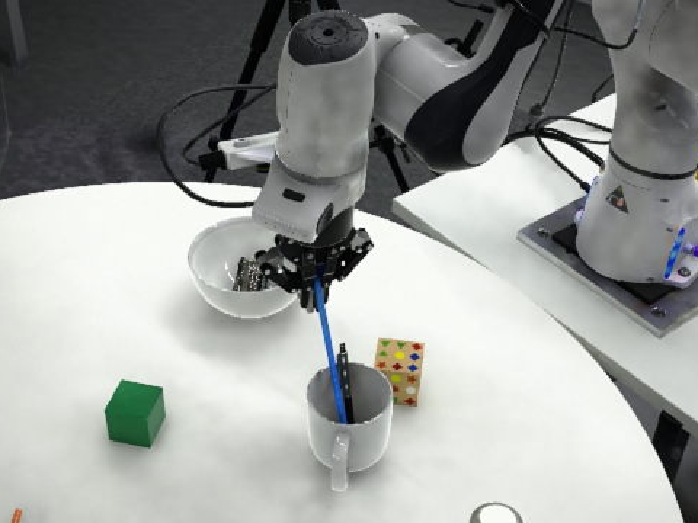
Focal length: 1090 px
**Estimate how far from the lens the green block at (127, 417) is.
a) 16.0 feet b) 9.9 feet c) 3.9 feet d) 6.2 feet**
c

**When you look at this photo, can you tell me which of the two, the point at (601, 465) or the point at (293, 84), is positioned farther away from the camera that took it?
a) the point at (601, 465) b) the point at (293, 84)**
a

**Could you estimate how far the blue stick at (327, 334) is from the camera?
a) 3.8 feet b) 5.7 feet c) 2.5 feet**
a

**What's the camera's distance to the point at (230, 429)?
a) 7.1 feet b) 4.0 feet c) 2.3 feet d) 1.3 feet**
b

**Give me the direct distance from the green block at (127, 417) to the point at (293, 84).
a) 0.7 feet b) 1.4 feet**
b

